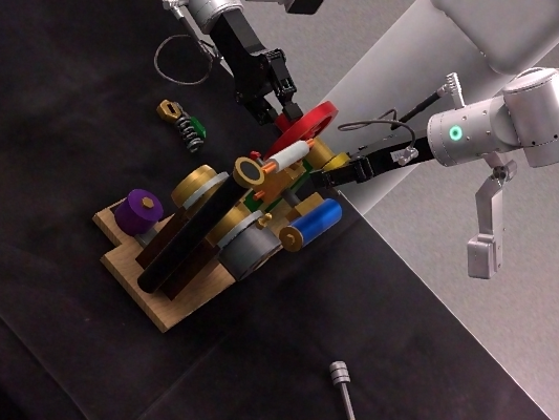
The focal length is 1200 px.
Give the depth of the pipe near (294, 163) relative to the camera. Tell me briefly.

Maybe 1.23 m.

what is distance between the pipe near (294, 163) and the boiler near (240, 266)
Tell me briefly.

Around 0.15 m.

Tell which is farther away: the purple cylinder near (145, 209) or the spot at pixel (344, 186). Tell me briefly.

Probably the spot at pixel (344, 186).

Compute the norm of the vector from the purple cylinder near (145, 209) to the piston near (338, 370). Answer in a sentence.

That's roughly 0.27 m.

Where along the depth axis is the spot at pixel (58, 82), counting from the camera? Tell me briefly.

1.31 m.

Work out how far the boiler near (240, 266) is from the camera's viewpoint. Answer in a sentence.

It's roughly 1.14 m from the lens.

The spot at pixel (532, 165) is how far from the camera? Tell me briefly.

About 1.17 m.

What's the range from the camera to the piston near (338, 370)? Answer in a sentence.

The piston near (338, 370) sits about 1.27 m away.

